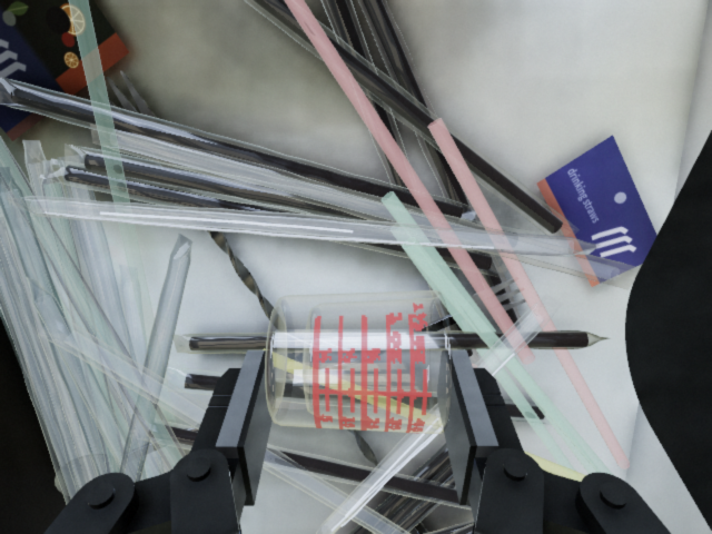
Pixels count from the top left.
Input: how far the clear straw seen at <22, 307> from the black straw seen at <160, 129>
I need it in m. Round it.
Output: 0.10m
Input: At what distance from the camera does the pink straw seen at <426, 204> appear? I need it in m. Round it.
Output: 0.17m
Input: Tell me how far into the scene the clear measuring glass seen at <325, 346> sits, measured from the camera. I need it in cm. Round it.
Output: 13cm
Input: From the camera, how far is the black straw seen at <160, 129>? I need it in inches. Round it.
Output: 7in
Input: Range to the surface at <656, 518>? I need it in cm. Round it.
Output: 9cm
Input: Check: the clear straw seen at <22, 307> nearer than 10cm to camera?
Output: no
